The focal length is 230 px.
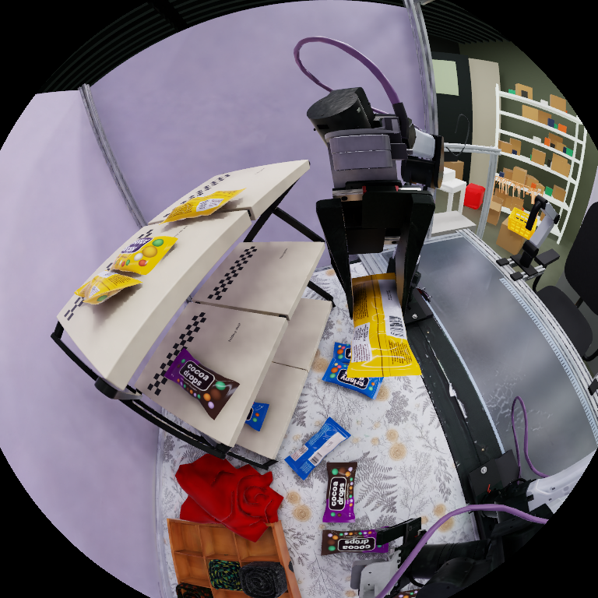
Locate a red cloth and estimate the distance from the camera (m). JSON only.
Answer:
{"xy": [218, 492], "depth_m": 0.307}

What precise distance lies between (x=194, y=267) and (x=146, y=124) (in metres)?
0.67

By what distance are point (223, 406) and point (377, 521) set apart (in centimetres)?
39.1

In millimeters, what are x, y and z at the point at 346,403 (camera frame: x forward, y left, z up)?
(492, -112, -245)

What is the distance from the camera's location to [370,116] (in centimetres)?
19.3

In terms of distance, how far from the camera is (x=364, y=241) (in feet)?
0.79

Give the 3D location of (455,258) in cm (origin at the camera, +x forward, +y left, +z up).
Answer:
(73.9, -60.8, 15.8)

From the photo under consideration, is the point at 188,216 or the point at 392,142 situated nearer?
the point at 392,142

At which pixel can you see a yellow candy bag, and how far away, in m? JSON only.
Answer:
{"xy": [379, 321], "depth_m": 0.208}

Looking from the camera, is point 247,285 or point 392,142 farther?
point 247,285

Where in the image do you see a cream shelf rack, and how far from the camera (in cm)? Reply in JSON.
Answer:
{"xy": [228, 311], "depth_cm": 44.4}

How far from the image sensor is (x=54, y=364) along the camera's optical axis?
0.26 meters

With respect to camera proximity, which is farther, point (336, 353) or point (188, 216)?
point (336, 353)

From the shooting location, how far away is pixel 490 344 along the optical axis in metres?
0.48

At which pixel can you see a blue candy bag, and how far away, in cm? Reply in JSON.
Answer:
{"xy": [309, 452], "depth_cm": 41.1}

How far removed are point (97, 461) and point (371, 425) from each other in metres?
0.62

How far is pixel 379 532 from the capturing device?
176 mm

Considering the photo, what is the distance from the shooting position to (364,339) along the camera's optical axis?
0.656 feet

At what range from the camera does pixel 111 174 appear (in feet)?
1.59

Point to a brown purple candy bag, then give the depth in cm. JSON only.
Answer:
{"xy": [340, 479], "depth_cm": 35.7}

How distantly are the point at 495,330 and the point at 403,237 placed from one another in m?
0.58

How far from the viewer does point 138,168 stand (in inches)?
21.03
